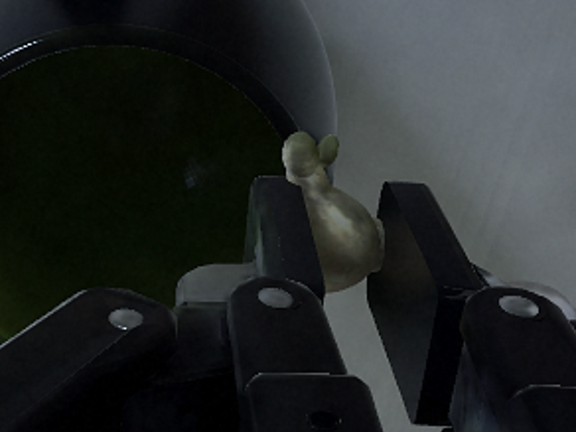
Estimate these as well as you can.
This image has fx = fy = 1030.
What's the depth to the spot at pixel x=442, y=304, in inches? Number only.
5.4
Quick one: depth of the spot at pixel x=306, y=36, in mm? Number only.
240
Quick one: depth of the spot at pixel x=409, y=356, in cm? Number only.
15.0
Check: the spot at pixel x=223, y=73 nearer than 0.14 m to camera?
No
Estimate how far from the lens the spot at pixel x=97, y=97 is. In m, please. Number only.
0.309
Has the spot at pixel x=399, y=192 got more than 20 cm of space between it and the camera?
No
